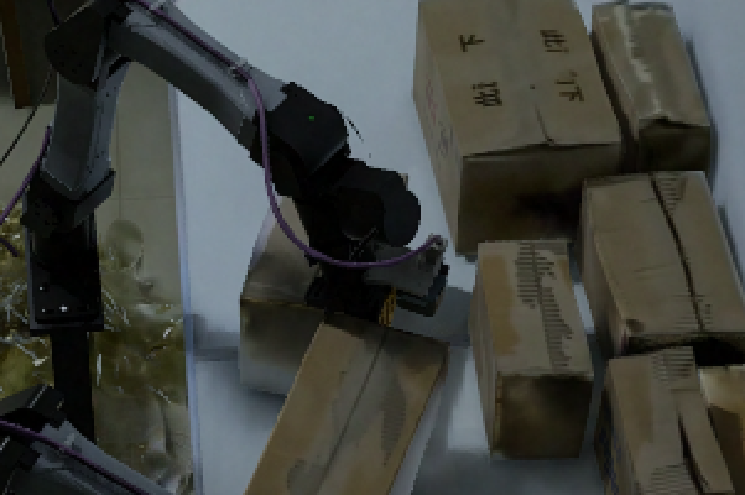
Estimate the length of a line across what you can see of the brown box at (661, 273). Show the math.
Real span ~ 17.7 cm
Edge pixels: (585, 294), (732, 254)
Span in the image = sqrt((732 - 585)**2 + (294 - 254)**2) = 152 px
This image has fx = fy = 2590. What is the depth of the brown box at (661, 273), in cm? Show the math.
Depth = focal length * real span / span in the image = 2590 * 17.7 / 152 = 301.6 cm
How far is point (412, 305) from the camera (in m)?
2.558
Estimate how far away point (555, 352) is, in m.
2.673
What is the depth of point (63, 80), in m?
2.611
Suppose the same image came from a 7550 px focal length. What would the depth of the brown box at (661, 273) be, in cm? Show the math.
Depth = focal length * real span / span in the image = 7550 * 17.7 / 152 = 879.2 cm
